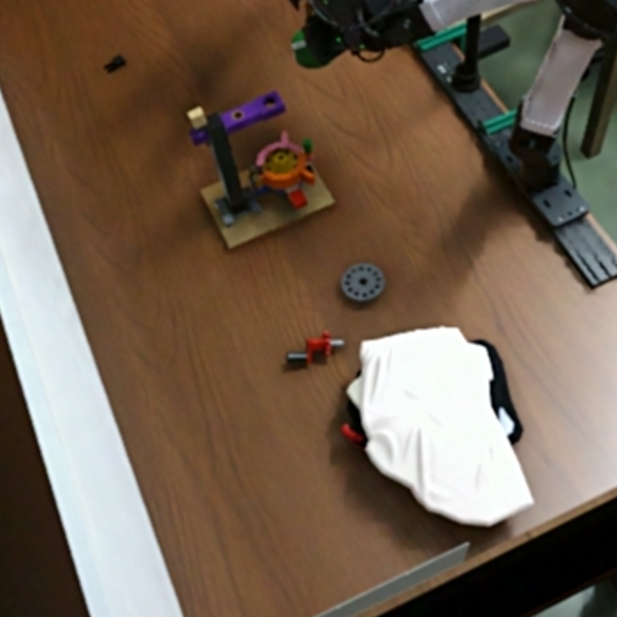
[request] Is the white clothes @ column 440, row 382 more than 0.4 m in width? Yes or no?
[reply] no
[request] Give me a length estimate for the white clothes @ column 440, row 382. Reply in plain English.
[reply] Estimated 0.28 m.
